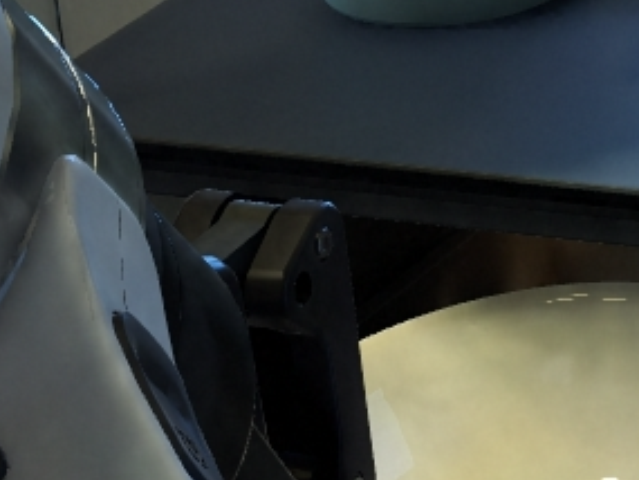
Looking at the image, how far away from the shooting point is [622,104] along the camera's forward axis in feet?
3.602

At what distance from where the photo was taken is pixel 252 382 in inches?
34.83

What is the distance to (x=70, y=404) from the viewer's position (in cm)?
79.7

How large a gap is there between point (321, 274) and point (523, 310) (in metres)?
0.158

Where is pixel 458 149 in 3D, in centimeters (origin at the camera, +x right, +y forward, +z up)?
(2.7, 108.5, 1.8)

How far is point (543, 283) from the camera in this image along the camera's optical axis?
130.4cm

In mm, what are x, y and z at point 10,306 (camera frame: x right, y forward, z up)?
(-45, 803, -10)

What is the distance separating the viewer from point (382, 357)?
109.8 centimetres

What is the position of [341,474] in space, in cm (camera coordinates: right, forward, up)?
(0.4, 96.1, -4.1)

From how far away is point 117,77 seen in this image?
114.6 centimetres

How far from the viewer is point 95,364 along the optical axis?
798 millimetres

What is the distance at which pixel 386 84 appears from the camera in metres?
1.124

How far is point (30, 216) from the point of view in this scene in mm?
806
